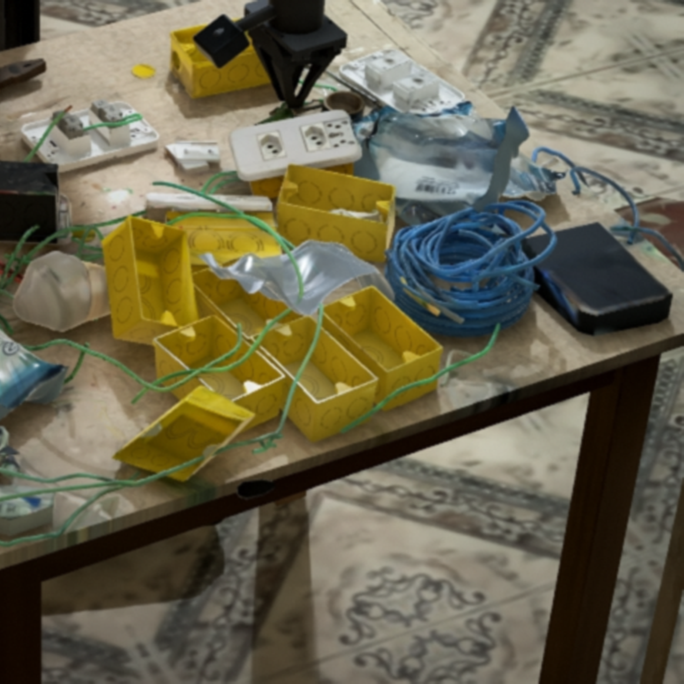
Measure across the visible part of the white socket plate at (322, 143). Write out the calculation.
Physical size ≈ 12.5 cm
Edges: (232, 157), (355, 133)
Size in the image = √((355 − 232)² + (157 − 133)²) = 125 px
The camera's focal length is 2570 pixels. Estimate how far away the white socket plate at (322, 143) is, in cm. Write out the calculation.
Distance from the camera = focal length × physical size ÷ size in the image = 2570 × 12.5 ÷ 125 = 257.0 cm
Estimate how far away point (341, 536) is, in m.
3.255
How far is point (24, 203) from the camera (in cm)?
244.5
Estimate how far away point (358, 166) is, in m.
2.557
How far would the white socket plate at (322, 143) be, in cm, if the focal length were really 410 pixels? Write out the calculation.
Distance from the camera = focal length × physical size ÷ size in the image = 410 × 12.5 ÷ 125 = 41.0 cm
